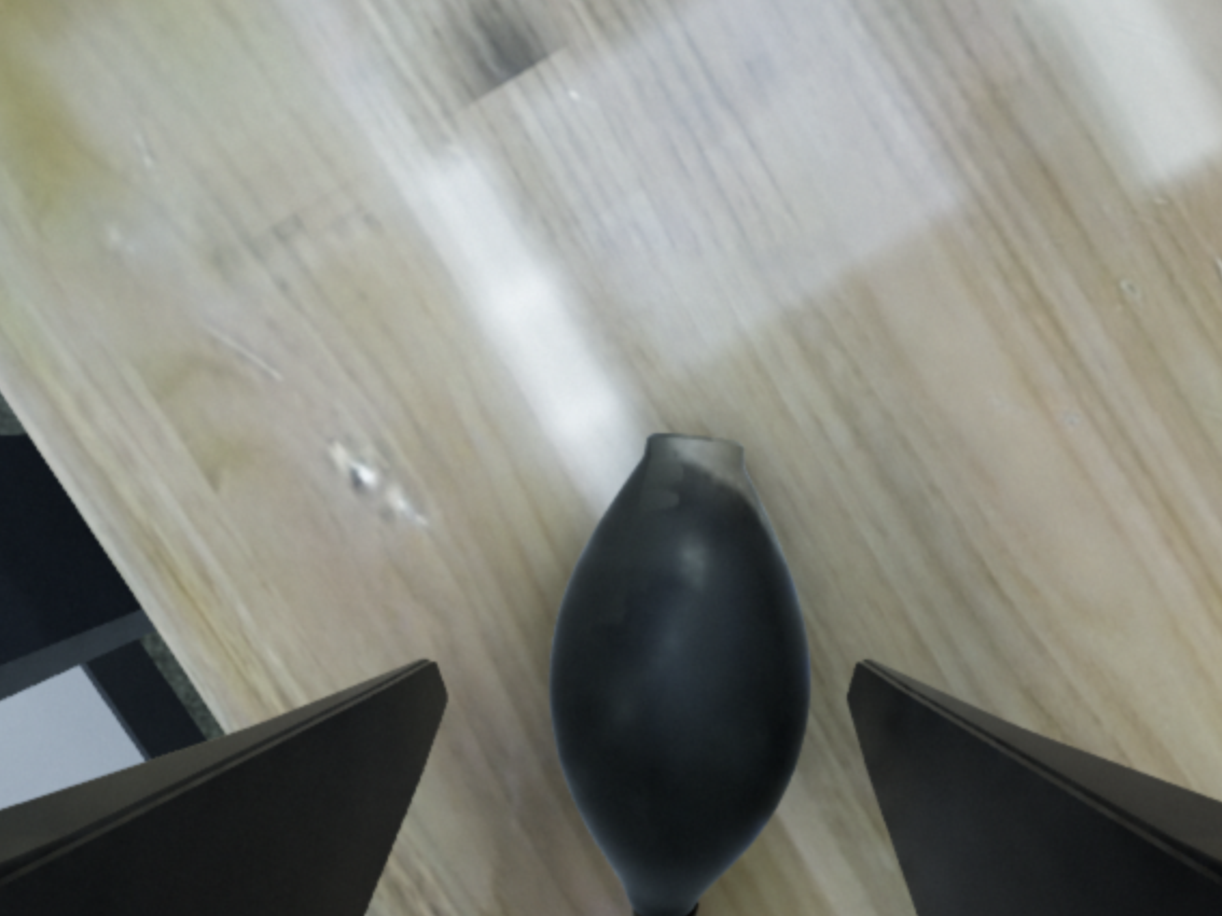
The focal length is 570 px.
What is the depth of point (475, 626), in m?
0.142
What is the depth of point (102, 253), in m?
0.136
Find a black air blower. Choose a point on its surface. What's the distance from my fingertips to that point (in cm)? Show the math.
Where the fingertips would meet: at (646, 677), depth ~ 10.3 cm
Black air blower: at (686, 669), depth ~ 9.1 cm
Ahead = object depth - fingertip depth = 9.1 - 10.3 = -1.2 cm
Right of the fingertips ~ 0.7 cm
Down from the fingertips ~ -0.6 cm
Total distance = sqrt(ahead**2 + right**2 + down**2) = sqrt((-1.2)**2 + 0.7**2 + (-0.6)**2) = 1.5 cm
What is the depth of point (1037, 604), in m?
0.146
